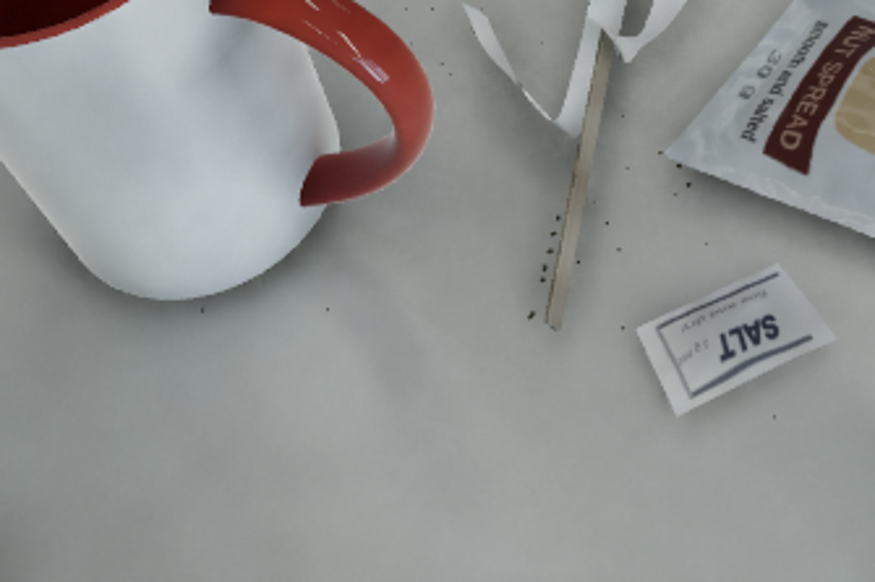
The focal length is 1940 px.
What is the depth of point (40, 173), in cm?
43.7
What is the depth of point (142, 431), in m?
0.460
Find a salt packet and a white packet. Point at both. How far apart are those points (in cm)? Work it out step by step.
Salt packet: at (730, 317), depth ≈ 44.4 cm
White packet: at (831, 126), depth ≈ 46.2 cm
Gap across the image ≈ 5.1 cm
Depth gap = 46.2 - 44.4 = 1.8 cm
Straight-line distance = √(gap across the image² + depth gap²) = √(5.1² + 1.8²) = 5.4 cm
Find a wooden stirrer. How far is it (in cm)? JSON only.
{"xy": [573, 233], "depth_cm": 46.4}
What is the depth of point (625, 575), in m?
0.414
